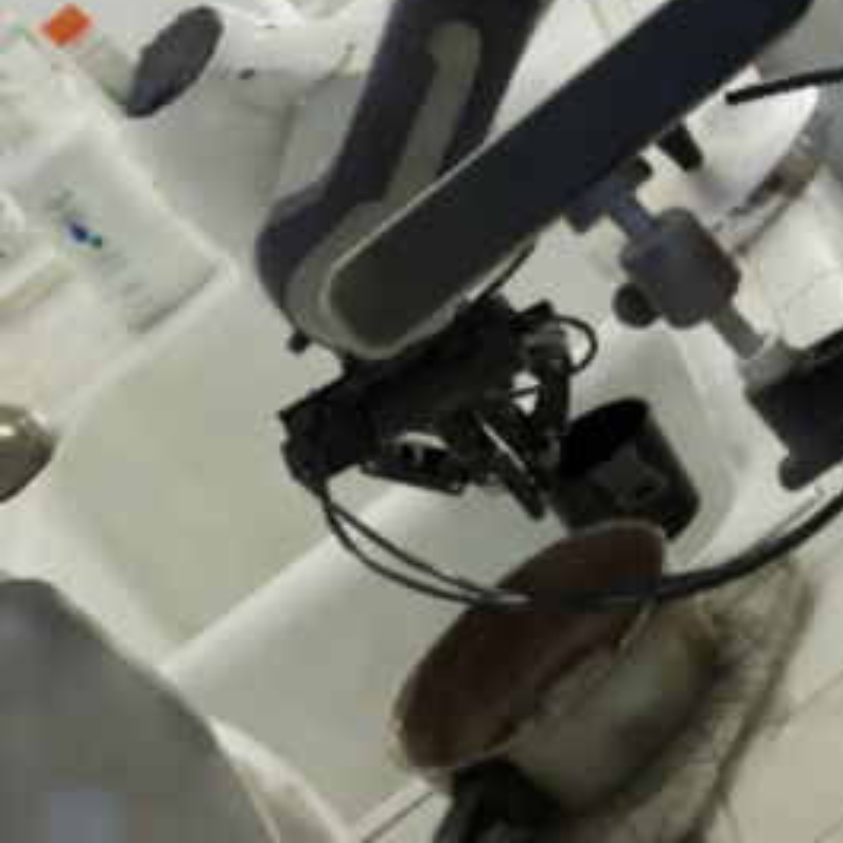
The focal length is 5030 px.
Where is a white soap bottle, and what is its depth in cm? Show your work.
Pixel: (116, 246)
Edge pixels: (43, 235), (130, 159)
Size in the image = sqrt((130 - 43)**2 + (235 - 159)**2) = 116 px
Real size ~ 7.2 cm
Depth = focal length * real size / size in the image = 5030 * 7.2 / 116 = 312.2 cm
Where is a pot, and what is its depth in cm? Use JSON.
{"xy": [612, 733], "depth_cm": 221.2}
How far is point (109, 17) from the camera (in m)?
3.19
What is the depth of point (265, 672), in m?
2.76
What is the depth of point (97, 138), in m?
3.12
